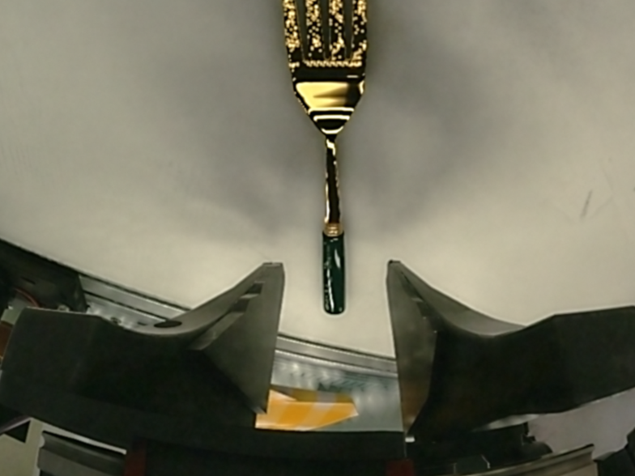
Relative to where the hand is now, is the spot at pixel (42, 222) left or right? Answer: Left
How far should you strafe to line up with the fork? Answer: Left by 0.5 centimeters
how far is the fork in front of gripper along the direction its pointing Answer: 2.1 centimeters
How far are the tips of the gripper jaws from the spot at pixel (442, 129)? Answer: 7.0 centimeters
